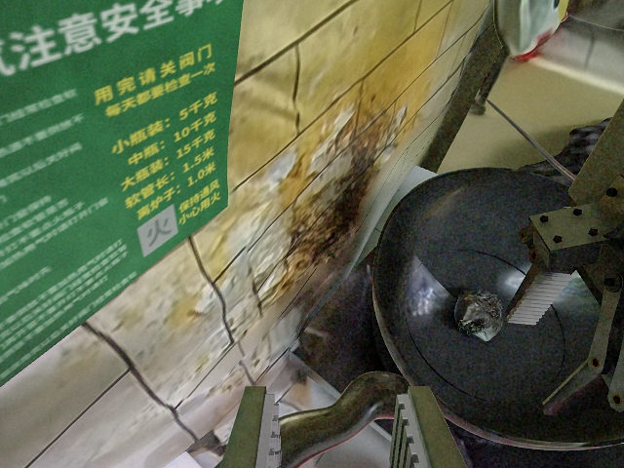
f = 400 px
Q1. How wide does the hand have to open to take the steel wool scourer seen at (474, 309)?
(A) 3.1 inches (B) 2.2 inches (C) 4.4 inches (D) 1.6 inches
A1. (B)

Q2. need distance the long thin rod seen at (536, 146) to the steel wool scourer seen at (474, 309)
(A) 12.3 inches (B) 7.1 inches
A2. (B)

